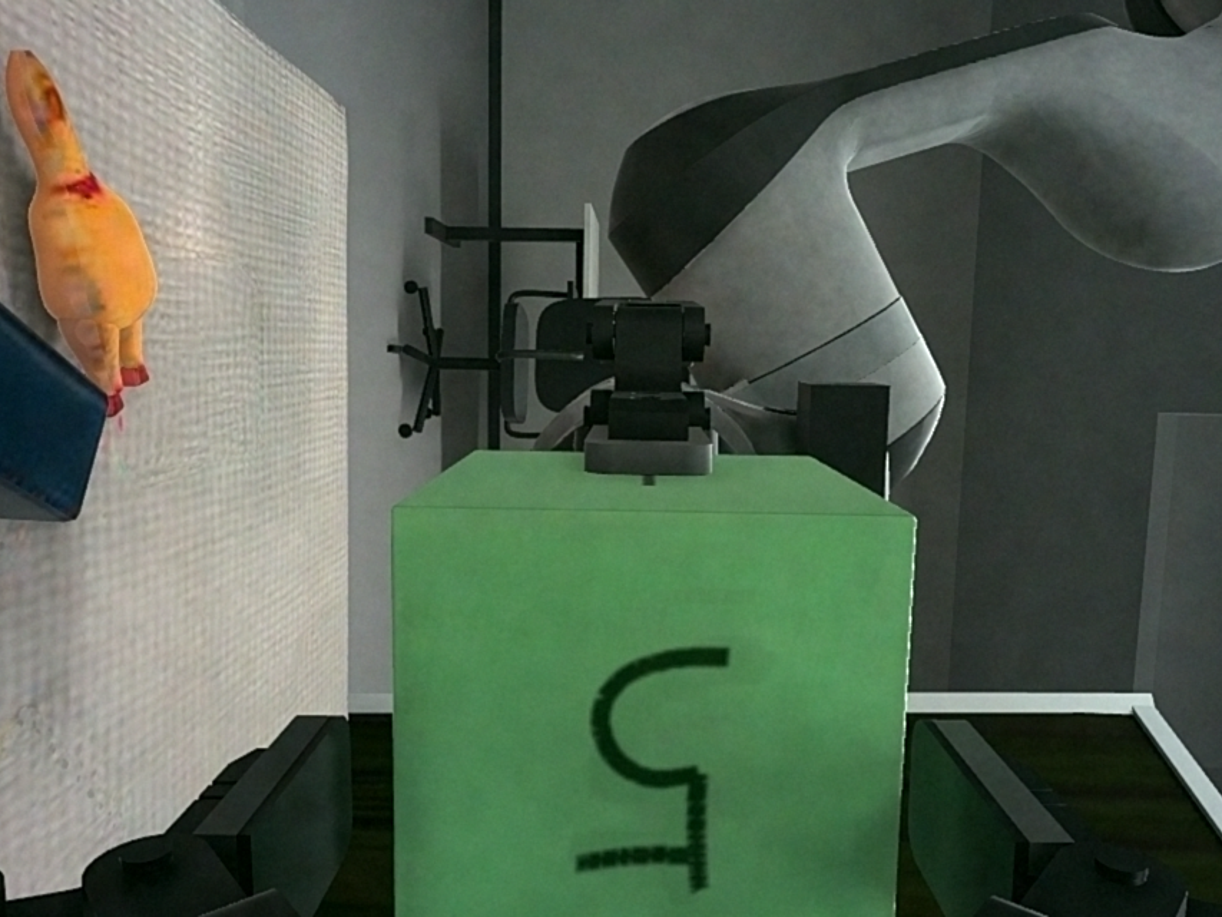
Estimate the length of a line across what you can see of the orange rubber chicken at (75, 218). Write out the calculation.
Actual size ≈ 15.1 cm
Edges: (19, 48), (132, 386)
Size in pixels = √((132 - 19)² + (386 - 48)²) = 356 px
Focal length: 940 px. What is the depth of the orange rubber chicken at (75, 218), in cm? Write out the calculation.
Distance from the camera = focal length × actual size / size in pixels = 940 × 15.1 / 356 = 39.9 cm
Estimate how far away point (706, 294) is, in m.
0.379
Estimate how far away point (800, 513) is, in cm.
12.3
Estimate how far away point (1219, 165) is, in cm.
41.5
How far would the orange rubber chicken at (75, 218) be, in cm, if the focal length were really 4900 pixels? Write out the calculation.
Distance from the camera = focal length × actual size / size in pixels = 4900 × 15.1 / 356 = 207.8 cm
